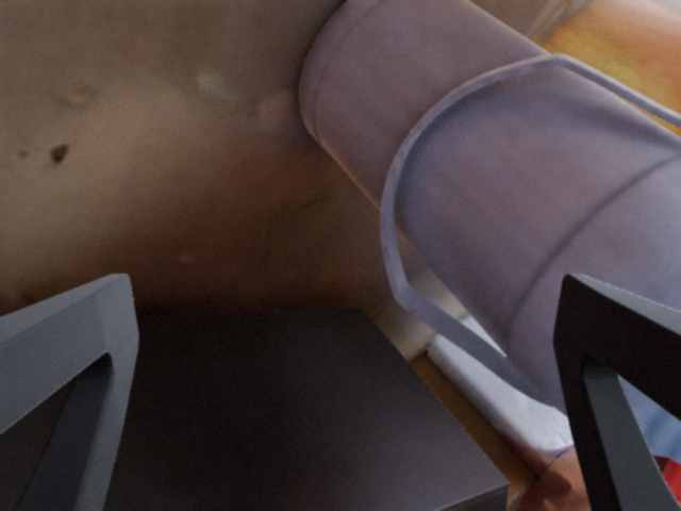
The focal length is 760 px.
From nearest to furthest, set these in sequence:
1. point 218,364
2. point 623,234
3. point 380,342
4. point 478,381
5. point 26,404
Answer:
1. point 26,404
2. point 623,234
3. point 218,364
4. point 380,342
5. point 478,381

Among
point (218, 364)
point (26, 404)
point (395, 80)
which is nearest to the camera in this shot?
point (26, 404)

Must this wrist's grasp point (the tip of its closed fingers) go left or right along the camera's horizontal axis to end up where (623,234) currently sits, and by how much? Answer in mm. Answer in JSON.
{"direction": "right", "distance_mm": 133}

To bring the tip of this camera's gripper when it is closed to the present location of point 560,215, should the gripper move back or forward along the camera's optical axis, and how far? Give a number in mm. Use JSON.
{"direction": "forward", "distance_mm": 250}

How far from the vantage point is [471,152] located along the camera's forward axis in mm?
417

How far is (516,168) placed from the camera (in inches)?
15.74

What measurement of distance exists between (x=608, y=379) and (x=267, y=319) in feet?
1.693

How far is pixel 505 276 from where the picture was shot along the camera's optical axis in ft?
1.309

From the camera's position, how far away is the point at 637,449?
0.361ft

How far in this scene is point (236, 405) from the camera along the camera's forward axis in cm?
52.0

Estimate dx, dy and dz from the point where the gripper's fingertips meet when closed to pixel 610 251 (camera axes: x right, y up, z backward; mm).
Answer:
(127, 11, -231)

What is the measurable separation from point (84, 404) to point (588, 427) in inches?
2.99

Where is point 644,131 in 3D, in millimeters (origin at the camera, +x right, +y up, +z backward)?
(160, 65, -400)

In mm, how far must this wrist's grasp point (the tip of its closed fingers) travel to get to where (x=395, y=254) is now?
333

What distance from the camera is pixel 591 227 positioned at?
0.368 metres

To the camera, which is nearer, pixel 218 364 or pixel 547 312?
pixel 547 312

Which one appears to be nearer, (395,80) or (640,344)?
(640,344)

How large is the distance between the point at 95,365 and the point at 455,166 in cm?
32.8

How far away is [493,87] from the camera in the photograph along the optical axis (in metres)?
0.428

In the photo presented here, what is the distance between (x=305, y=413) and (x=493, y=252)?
214 mm

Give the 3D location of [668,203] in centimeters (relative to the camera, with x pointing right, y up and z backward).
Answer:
(15.6, 2.4, -36.1)

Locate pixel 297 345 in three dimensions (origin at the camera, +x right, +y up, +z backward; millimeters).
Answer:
(-35, -73, -614)

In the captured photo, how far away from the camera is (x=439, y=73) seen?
44.5 cm

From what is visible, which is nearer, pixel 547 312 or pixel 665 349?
pixel 665 349

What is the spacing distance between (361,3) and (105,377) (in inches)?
16.59

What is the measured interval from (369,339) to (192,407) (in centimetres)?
22.0

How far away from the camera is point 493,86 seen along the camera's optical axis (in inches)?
16.86
